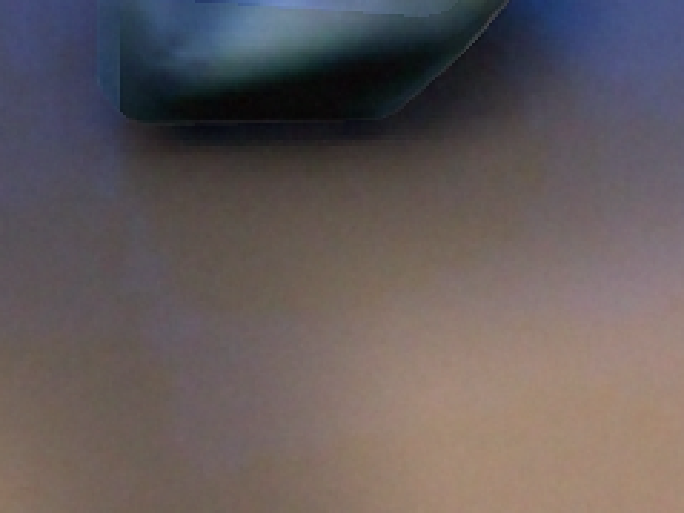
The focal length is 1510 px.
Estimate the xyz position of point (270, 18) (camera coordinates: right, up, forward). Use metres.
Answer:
(-0.007, 0.022, 0.137)

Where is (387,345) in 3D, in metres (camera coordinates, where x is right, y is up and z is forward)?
(0.004, -0.008, 0.143)

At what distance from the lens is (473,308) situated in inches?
5.66

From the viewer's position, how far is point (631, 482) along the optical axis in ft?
0.445

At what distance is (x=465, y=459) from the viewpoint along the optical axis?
138mm

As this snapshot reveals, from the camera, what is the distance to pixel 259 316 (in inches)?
5.70

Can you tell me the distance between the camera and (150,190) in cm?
15.1

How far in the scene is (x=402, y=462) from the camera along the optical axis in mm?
138

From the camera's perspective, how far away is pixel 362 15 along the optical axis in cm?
13.7

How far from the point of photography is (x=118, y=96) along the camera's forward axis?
0.481 feet

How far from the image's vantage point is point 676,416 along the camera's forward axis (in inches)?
5.44
